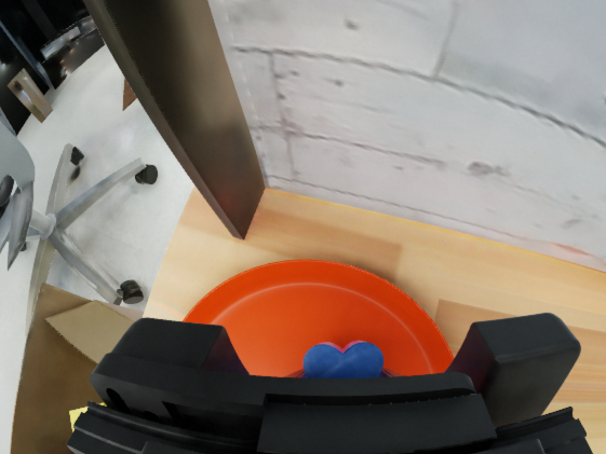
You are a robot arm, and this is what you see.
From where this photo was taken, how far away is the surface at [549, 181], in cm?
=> 12.1
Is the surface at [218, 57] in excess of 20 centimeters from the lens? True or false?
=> false
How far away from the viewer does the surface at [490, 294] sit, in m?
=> 0.181
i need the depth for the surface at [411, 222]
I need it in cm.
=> 20.6
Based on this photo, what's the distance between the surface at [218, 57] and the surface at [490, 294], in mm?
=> 212
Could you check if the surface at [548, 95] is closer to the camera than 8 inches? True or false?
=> true
